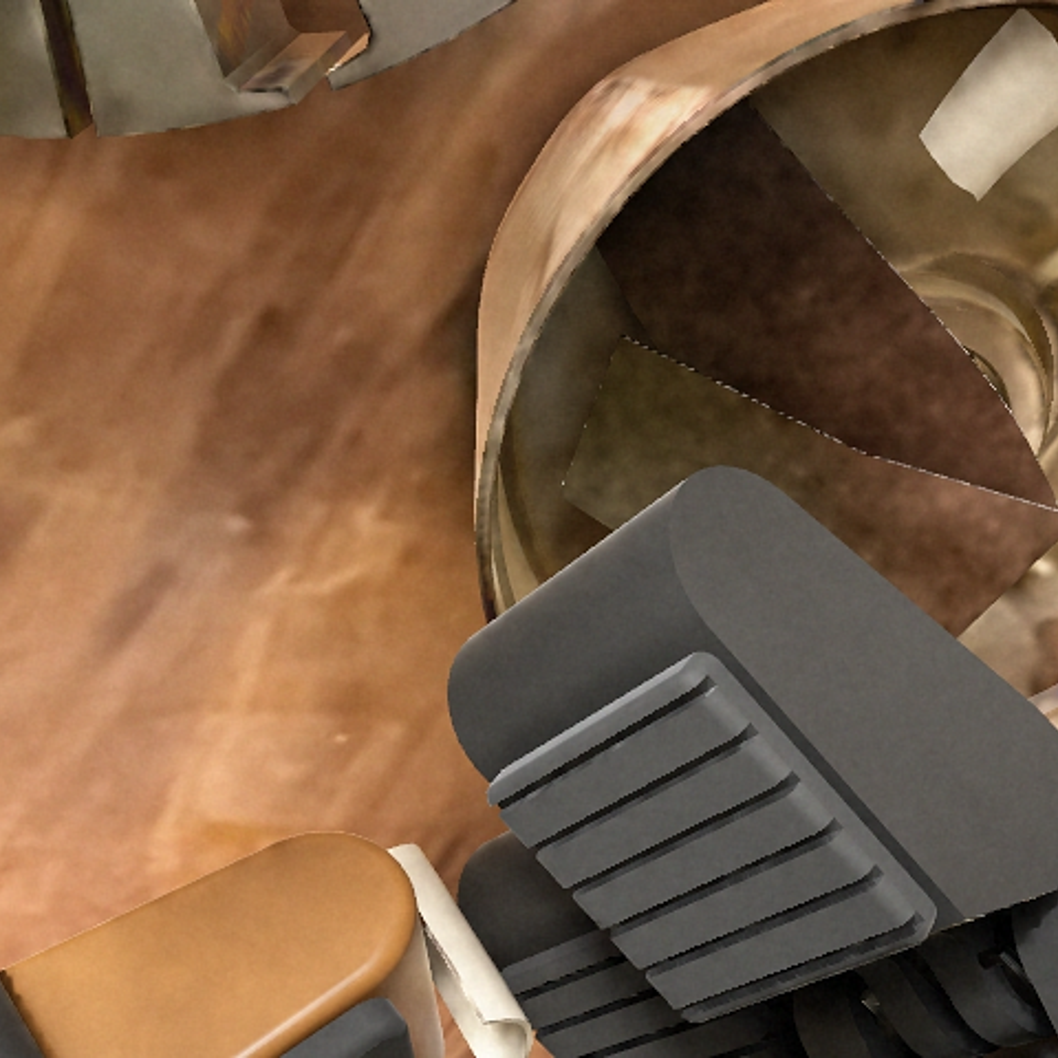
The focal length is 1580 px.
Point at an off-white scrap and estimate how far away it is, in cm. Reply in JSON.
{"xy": [979, 131], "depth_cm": 16.1}
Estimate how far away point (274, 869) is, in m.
0.122
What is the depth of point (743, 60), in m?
0.134
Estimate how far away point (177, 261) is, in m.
0.164
